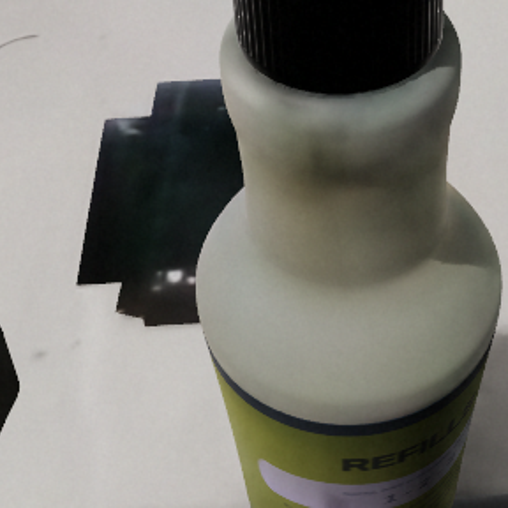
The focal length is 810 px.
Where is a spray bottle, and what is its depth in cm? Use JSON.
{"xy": [392, 265], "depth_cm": 15.4}
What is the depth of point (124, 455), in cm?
28.6
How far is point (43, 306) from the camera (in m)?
0.327
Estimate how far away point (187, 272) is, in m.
0.337
